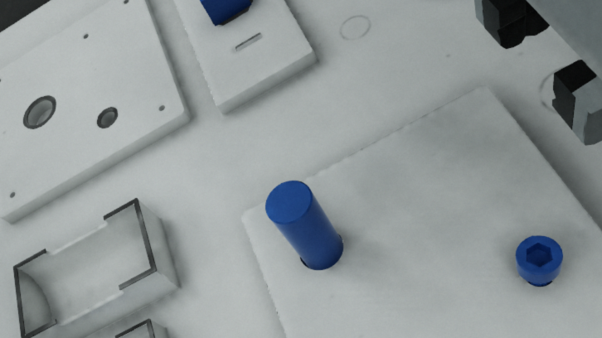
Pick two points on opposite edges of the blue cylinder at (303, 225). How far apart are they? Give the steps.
True span ≈ 1.5 cm
Edge pixels: (286, 239), (324, 211)
Span in pixels = sqrt((324 - 286)^2 + (239 - 211)^2) = 47 px
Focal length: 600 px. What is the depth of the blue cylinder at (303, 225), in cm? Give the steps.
Depth = focal length * true span / span in pixels = 600 * 1.5 / 47 = 19.1 cm
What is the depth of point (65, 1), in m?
0.377
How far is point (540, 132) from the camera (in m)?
0.221
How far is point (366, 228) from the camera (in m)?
0.215
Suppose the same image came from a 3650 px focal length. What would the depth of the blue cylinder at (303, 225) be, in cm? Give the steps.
Depth = focal length * true span / span in pixels = 3650 * 1.5 / 47 = 116.5 cm
